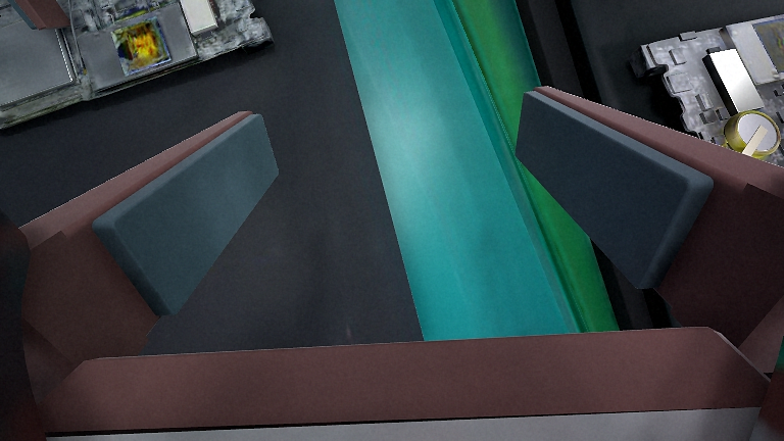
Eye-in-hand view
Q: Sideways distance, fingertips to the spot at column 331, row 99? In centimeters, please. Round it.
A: 3 centimeters to the left
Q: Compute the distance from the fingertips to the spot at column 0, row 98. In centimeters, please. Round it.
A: 21 centimeters
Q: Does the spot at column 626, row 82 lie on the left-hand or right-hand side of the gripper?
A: right
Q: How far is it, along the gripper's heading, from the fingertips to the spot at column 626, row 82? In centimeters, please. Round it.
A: 5 centimeters
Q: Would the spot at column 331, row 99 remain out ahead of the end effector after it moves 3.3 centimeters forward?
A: yes
